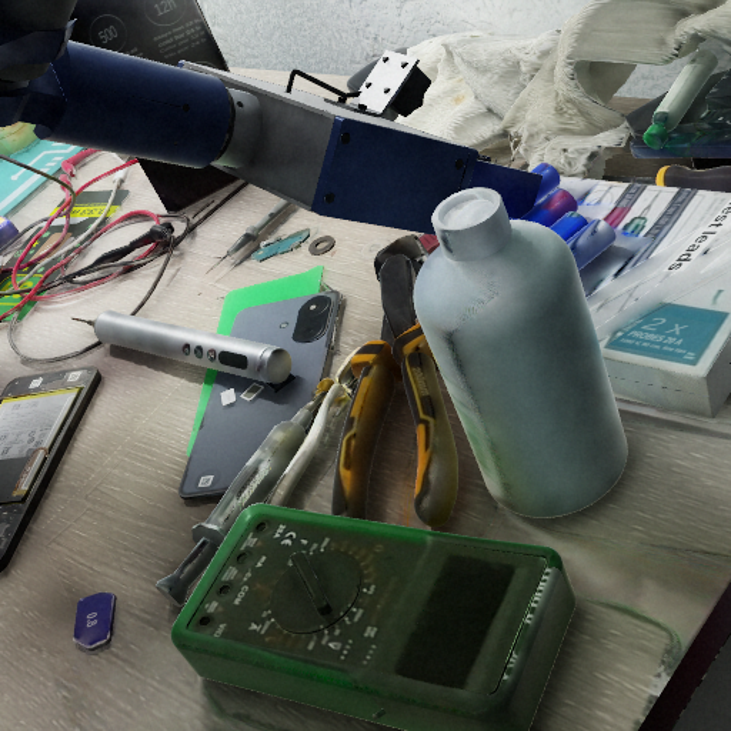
Let me know the depth of the green multimeter at column 496, row 638. Use centimeters. A rough figure will do.
=> ~47 cm
How wide is the white bottle at column 516, row 326, for grasping purposes? Use centimeters. A rough figure will do.
=> ~7 cm
